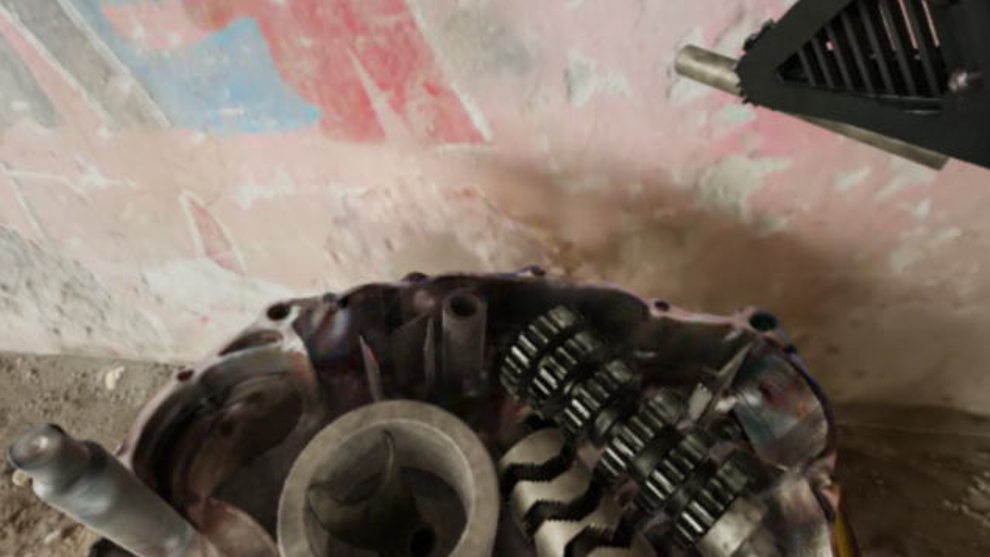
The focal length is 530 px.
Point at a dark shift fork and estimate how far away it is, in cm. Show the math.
Position in the image: (360, 521)
Edges: (325, 531), (411, 492)
Span in the image = sqrt((411 - 325)^2 + (531 - 492)^2) = 94 px
Actual span: about 3.8 cm
Depth = focal length * actual span / span in the image = 530 * 3.8 / 94 = 21.4 cm
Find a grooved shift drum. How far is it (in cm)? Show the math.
Position in the image: (579, 543)
Edges: (536, 550), (613, 500)
Span in the image = sqrt((613 - 536)^2 + (550 - 500)^2) = 92 px
Actual span: about 3.4 cm
Depth = focal length * actual span / span in the image = 530 * 3.4 / 92 = 19.6 cm
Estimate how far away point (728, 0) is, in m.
0.289
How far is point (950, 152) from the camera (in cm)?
12.7
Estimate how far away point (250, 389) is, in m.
0.220
